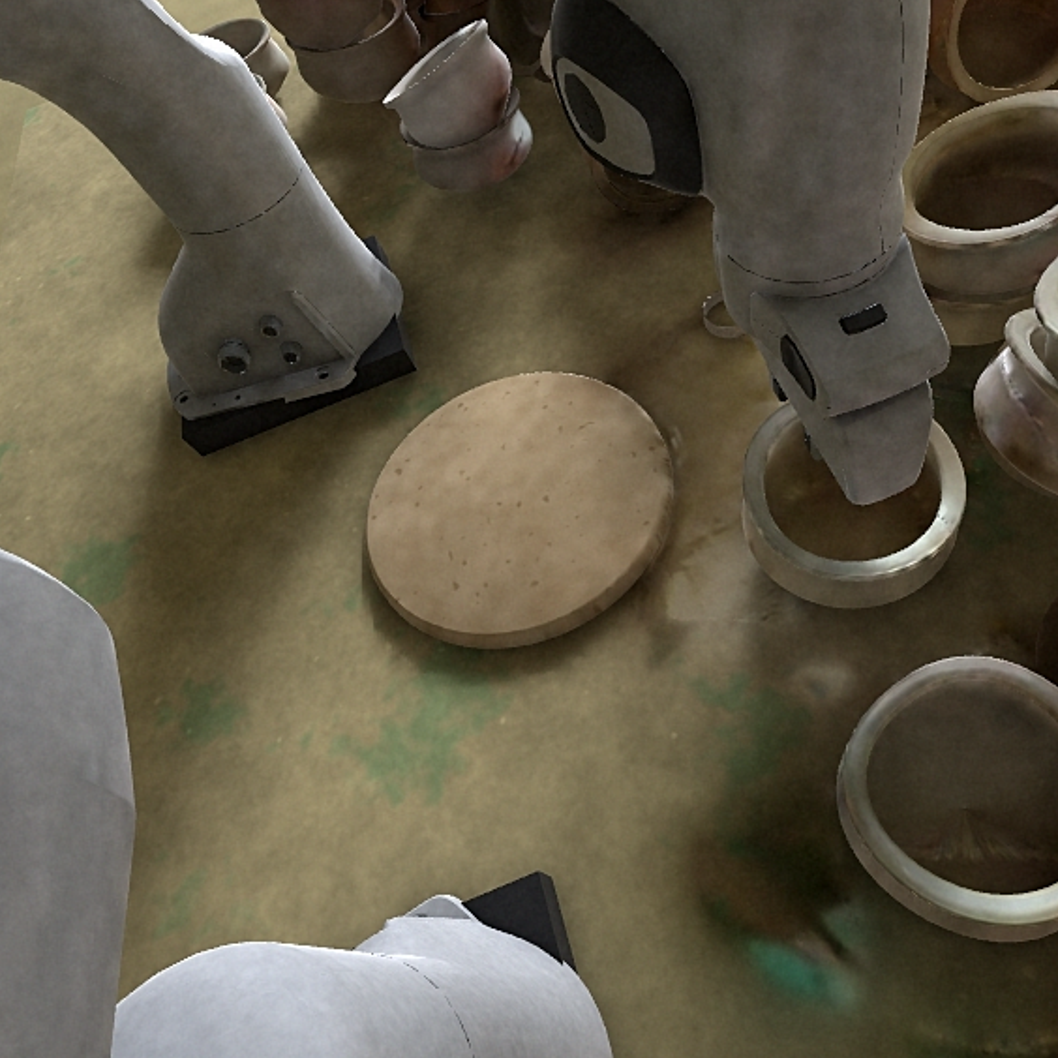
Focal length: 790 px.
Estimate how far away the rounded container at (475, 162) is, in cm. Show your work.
Real size: about 12.1 cm
Edge pixels: (414, 164), (528, 125)
Size in the image = sqrt((528 - 414)^2 + (164 - 125)^2) = 120 px
Depth = focal length * real size / size in the image = 790 * 12.1 / 120 = 79.7 cm
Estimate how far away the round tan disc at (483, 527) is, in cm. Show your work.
Real size: about 23.4 cm
Edge pixels: (377, 581), (663, 439)
Size in the image = sqrt((663 - 377)^2 + (581 - 439)^2) = 319 px
Depth = focal length * real size / size in the image = 790 * 23.4 / 319 = 57.9 cm
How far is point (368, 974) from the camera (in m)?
0.254
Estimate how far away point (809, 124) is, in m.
0.288
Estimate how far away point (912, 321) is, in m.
0.359
